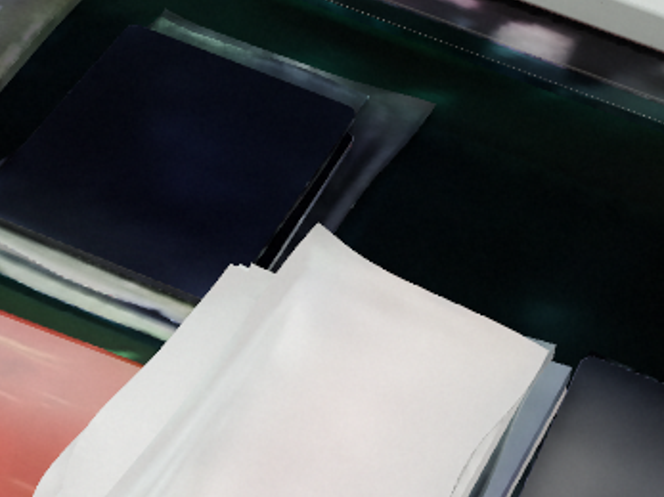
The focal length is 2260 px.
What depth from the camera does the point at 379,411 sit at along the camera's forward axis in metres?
1.328

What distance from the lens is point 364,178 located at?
5.555 feet

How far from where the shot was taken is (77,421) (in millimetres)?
1443

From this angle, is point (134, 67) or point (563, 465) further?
point (134, 67)

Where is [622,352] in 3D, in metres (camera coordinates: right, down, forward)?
(0.209, 0.075, 1.618)

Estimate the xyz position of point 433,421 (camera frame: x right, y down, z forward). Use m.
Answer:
(0.059, 0.101, 1.321)

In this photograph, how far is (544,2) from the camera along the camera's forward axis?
116.4 cm

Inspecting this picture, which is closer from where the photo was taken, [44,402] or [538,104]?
[44,402]

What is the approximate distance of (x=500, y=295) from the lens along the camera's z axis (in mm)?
1639

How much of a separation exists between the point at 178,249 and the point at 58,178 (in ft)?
0.350

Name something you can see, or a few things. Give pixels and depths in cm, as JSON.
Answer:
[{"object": "white sheet", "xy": [190, 350], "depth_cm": 137.9}, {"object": "dark navy rectangular slab", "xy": [152, 207], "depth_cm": 160.2}]

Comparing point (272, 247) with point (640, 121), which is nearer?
point (272, 247)

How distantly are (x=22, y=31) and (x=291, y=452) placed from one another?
52.7cm

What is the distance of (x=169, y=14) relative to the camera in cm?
180.7

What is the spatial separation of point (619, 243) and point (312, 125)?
0.815 feet

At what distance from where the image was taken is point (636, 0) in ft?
3.763

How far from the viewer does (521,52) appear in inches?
72.33

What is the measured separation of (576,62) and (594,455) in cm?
51.8
